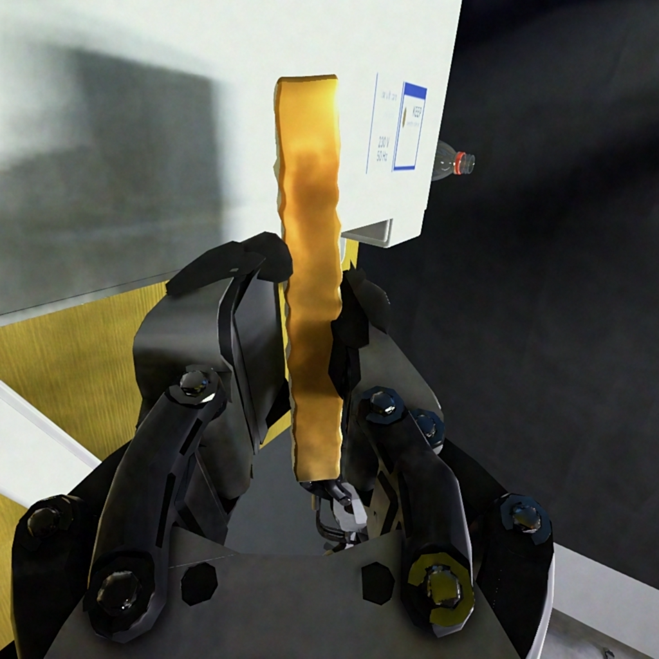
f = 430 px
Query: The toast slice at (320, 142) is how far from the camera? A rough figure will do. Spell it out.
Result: Nine centimetres
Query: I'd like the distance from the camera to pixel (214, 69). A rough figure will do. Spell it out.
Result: Nineteen centimetres
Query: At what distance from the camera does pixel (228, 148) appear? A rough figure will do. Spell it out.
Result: Twenty-one centimetres
